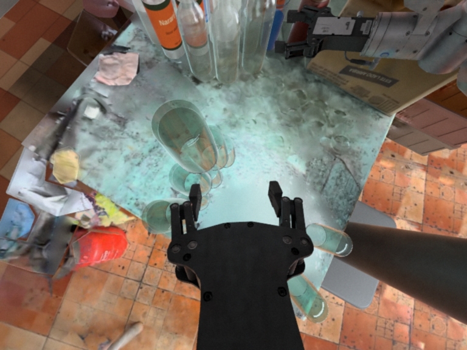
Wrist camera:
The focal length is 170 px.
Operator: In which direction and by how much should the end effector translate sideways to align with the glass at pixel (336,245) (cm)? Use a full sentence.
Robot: Measured sideways from the fingers, the position of the glass at pixel (336,245) is 22.3 centimetres right.
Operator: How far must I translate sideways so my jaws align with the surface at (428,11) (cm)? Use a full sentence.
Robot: The side offset from the fingertips to the surface at (428,11) works out to 26.8 centimetres right.
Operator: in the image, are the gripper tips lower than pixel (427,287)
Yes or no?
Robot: No.
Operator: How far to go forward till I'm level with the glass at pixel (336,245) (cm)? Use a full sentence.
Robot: The forward distance from the fingertips along the tool axis to the glass at pixel (336,245) is 6.8 centimetres.
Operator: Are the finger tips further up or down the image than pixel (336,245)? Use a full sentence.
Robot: The finger tips are further up in the image.
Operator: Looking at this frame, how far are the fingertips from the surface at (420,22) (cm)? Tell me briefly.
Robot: The surface at (420,22) sits 35.6 centimetres from the gripper's fingertips.
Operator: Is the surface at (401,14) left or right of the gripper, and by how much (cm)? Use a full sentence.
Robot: For the fingers to line up with the surface at (401,14), the hand should shift 25.8 centimetres right.
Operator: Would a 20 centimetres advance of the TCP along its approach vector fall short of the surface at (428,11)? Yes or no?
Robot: No.
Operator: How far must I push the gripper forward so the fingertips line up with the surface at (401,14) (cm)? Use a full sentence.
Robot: The remaining forward travel before the fingers are even with the surface at (401,14) is 20.2 centimetres.
